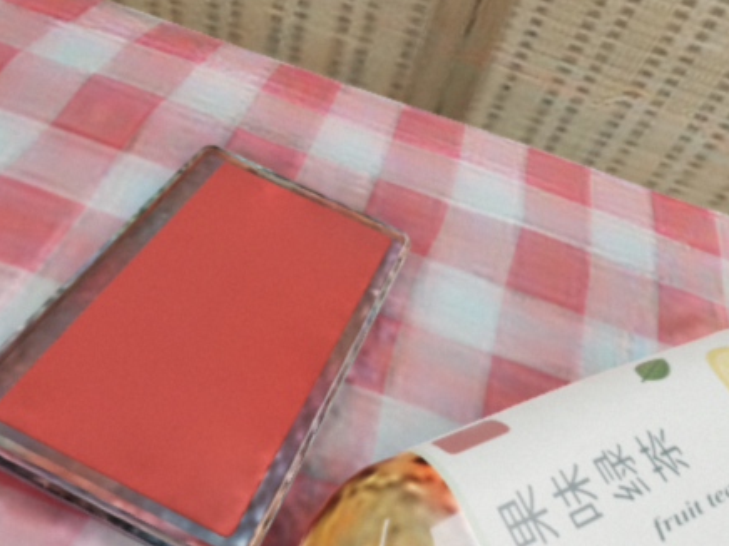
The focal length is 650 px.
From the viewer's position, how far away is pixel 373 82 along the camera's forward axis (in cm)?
60.8

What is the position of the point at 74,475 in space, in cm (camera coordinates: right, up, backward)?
(-6.8, -4.7, -16.1)

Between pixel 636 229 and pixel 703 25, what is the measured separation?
307mm

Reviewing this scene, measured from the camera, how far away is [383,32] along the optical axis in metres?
0.567

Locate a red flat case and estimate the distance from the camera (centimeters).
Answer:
[168,321], 19.1 centimeters

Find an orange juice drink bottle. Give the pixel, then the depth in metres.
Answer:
[688, 545], 0.130 metres

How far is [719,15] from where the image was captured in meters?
0.479

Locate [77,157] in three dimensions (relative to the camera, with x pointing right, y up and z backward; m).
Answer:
(-0.104, 0.044, -0.239)

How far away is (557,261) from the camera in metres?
0.256

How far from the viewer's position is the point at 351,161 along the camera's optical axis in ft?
0.888

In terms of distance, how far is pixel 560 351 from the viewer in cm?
23.3

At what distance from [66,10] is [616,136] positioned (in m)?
0.468

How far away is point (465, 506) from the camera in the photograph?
0.126 metres

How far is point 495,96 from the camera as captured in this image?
583 mm
